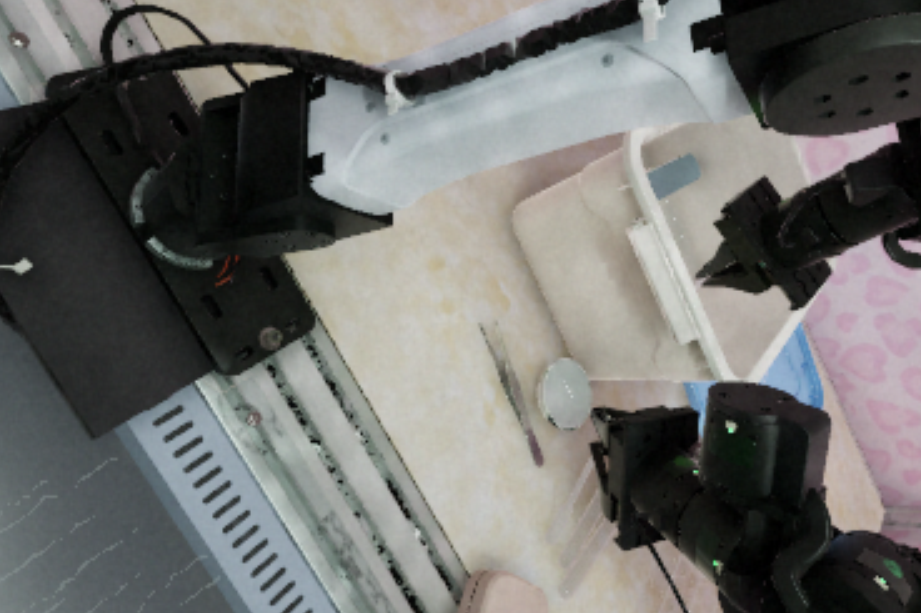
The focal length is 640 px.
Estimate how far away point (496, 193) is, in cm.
61.5
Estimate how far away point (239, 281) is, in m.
0.41
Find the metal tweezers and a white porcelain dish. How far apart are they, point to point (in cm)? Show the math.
Metal tweezers: at (516, 404), depth ≈ 55.7 cm
White porcelain dish: at (566, 379), depth ≈ 61.1 cm
Gap in the image plane ≈ 4.6 cm
Depth gap = 61.1 - 55.7 = 5.4 cm
Distance = sqrt(gap in the image plane^2 + depth gap^2) = sqrt(4.6^2 + 5.4^2) = 7.1 cm
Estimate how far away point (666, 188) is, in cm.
71.0
